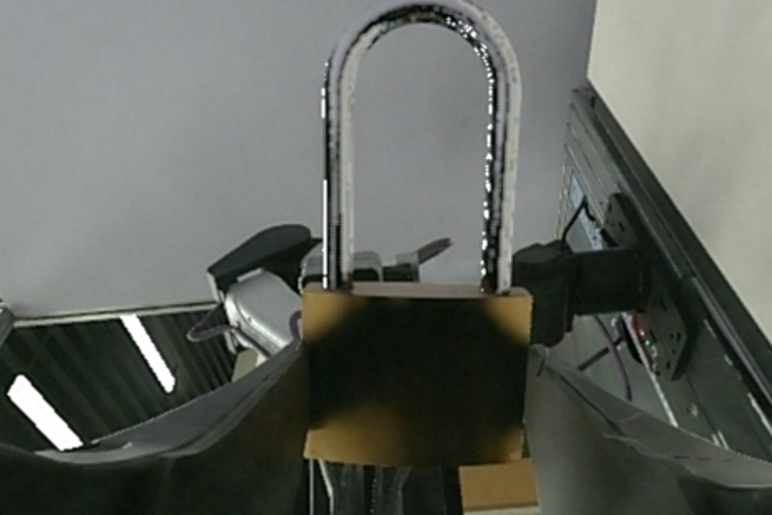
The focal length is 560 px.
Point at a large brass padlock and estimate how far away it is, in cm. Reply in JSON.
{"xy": [395, 378], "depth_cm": 13.9}
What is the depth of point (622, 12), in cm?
54.0
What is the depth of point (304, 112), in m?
0.742
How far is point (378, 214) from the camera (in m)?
0.860
